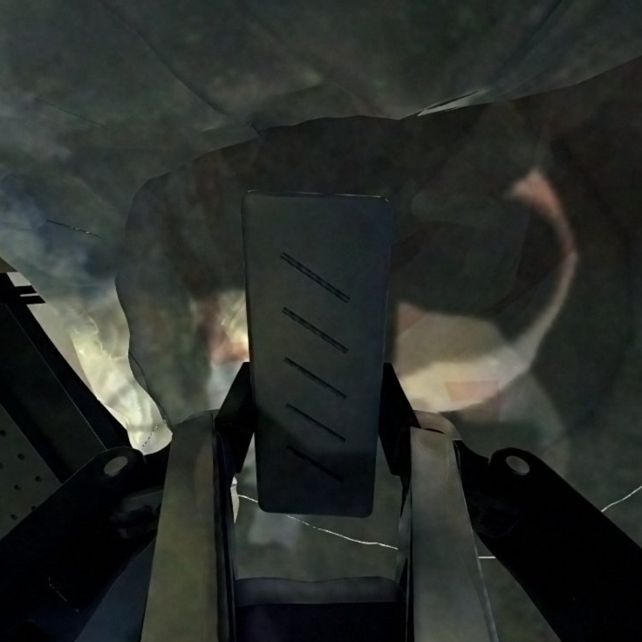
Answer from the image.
Figure out whether the spot at pixel [618, 211] or the board duster at [323, 447] is nearer the camera.
A: the spot at pixel [618, 211]
B: the board duster at [323, 447]
B
I'm trying to figure out if the spot at pixel [637, 71] or the spot at pixel [293, 86] is closer to the camera. Which?
A: the spot at pixel [637, 71]
B: the spot at pixel [293, 86]
B
What depth does the camera see the spot at pixel [16, 171] at?
A: 1.7 in
B: 2.9 in
B
Would you say the spot at pixel [395, 265] or the spot at pixel [17, 214] is farther from the camera?
A: the spot at pixel [395, 265]
B: the spot at pixel [17, 214]
A
